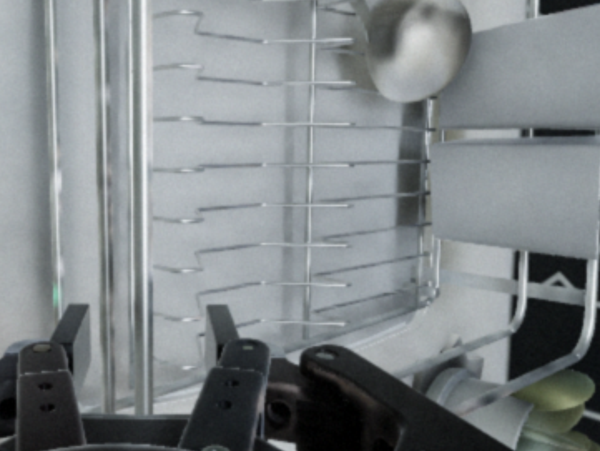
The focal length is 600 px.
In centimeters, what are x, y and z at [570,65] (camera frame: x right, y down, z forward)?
(15.7, -10.1, 43.0)

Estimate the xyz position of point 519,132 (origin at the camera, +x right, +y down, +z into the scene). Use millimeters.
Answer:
(200, -94, 670)

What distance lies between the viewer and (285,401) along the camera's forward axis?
149mm

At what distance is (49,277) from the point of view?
288mm

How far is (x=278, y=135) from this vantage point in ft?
1.336

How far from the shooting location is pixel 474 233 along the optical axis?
1.541 ft

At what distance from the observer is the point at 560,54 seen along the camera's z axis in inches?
16.94

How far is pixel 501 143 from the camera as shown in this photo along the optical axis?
0.456 m

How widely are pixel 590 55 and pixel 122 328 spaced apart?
1.088ft

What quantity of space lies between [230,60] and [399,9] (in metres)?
0.114

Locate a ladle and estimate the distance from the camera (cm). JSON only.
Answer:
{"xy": [416, 47], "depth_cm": 40.8}

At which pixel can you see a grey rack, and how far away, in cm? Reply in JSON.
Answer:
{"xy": [494, 202], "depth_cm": 46.1}

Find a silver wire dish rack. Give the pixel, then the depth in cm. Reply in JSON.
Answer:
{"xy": [142, 258], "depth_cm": 18.5}

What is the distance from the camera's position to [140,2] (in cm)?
17.5

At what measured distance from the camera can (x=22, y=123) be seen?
26.8 centimetres

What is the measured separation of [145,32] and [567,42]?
32.7cm

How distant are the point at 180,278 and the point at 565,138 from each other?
0.277m
